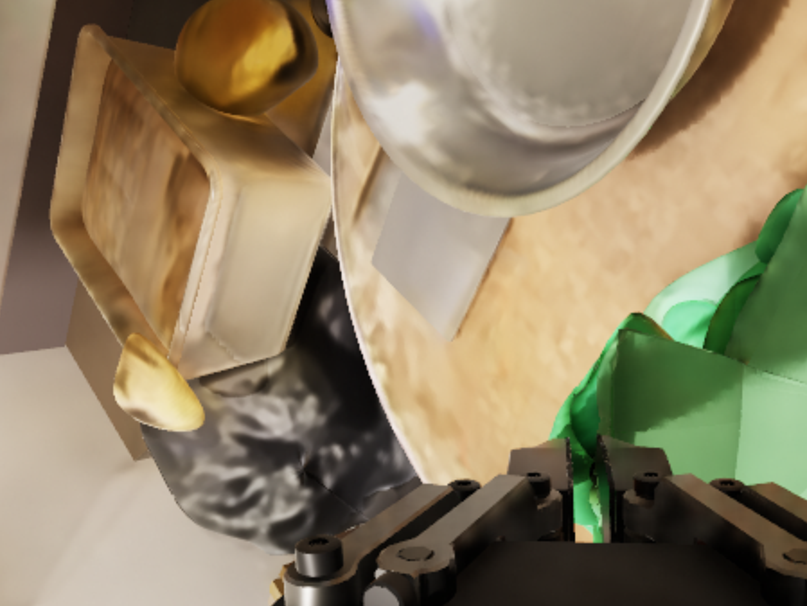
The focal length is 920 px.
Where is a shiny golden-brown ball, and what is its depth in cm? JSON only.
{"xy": [214, 62], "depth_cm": 56.3}
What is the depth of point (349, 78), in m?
0.377
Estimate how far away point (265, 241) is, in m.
0.562
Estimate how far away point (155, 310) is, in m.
0.598
